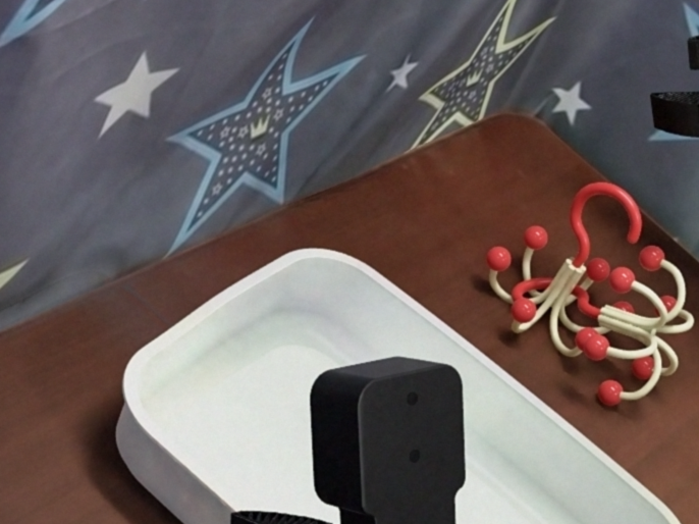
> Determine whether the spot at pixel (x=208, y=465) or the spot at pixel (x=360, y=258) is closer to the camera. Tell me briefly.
The spot at pixel (x=208, y=465) is nearer.
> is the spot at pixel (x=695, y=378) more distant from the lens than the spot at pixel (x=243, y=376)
yep
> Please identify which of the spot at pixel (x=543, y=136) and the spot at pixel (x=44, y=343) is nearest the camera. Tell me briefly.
It's the spot at pixel (x=44, y=343).
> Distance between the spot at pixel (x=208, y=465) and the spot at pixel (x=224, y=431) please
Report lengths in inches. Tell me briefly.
My estimate is 1.3 inches.
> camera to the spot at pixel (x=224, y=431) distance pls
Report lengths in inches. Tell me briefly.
42.9 inches, roughly.
